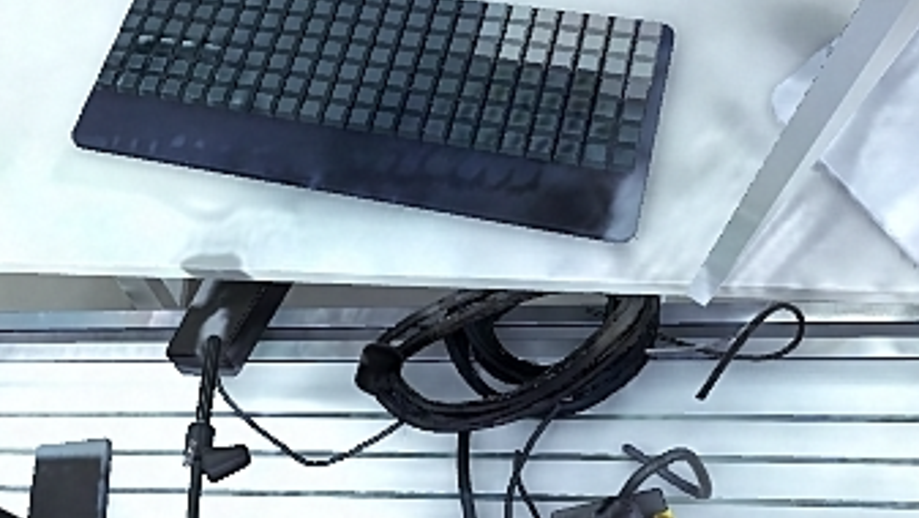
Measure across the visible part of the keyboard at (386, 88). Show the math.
Real size ~ 42.1 cm
Endpoints: (114, 40), (653, 135)
Apparent size = sqrt((653 - 114)**2 + (135 - 40)**2) = 547 px
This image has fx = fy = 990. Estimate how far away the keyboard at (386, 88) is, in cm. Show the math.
Distance = focal length * real size / apparent size = 990 * 42.1 / 547 = 76.2 cm
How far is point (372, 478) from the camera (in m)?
0.713
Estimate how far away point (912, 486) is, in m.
0.653
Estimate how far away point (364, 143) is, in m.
0.724
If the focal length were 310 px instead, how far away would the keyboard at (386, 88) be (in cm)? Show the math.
Distance = focal length * real size / apparent size = 310 * 42.1 / 547 = 23.9 cm
